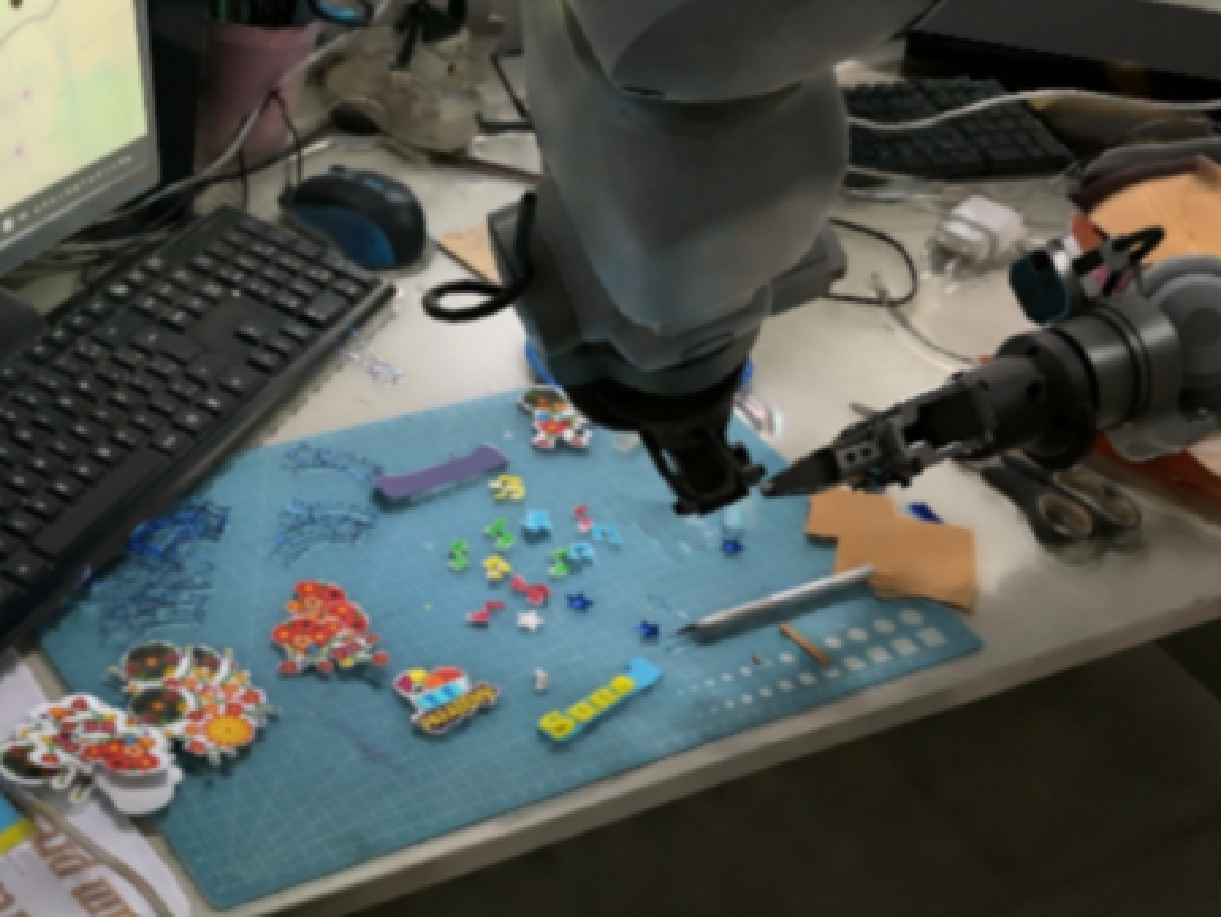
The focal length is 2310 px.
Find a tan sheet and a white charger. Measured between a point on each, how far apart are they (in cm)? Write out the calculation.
Tan sheet: at (923, 560), depth ≈ 128.7 cm
White charger: at (961, 226), depth ≈ 157.9 cm
Difference in the image plane ≈ 23.1 cm
Depth difference = 157.9 − 128.7 = 29.2 cm
Total distance = √(difference in the image plane² + depth difference²) = √(23.1² + 29.2²) = 37.2 cm
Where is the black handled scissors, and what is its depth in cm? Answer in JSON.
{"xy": [1026, 486], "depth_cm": 135.6}
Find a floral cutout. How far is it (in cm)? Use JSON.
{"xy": [139, 674], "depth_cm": 109.5}
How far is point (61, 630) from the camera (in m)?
1.116
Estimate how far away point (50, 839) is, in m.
1.006
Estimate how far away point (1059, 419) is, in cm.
125.6
